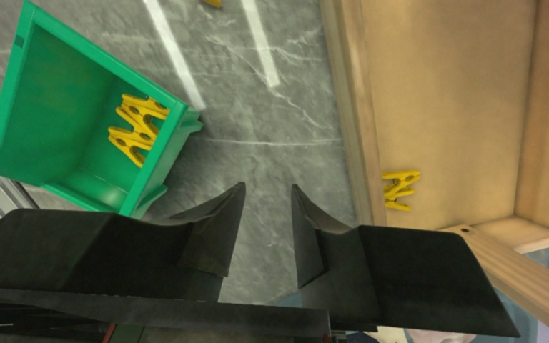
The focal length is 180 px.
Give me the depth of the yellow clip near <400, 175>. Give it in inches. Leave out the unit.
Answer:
9.1
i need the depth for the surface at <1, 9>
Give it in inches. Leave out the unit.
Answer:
7.4
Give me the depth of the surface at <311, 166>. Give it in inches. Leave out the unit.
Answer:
9.7
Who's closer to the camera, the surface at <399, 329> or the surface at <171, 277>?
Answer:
surface at <171, 277>
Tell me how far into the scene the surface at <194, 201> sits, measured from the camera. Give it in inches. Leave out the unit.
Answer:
10.1
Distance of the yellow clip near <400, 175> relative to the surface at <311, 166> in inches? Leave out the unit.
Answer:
4.4
